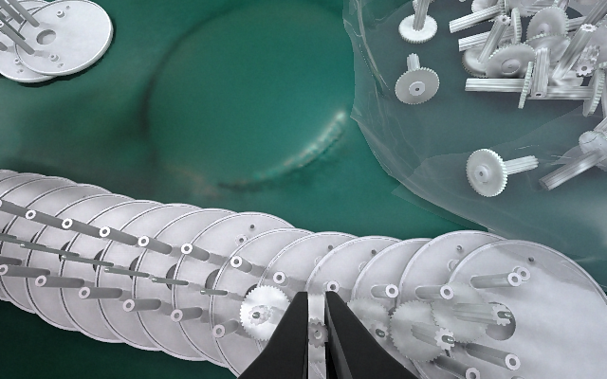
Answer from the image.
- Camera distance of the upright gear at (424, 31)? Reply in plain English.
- The range from the camera to the upright gear at (424, 31) is 175 millimeters.
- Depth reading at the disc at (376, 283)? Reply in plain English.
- As far as I can tell, the disc at (376, 283) is 126 millimeters from the camera.
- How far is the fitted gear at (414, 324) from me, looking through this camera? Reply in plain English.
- Measured from the camera, the fitted gear at (414, 324) is 114 millimeters away.
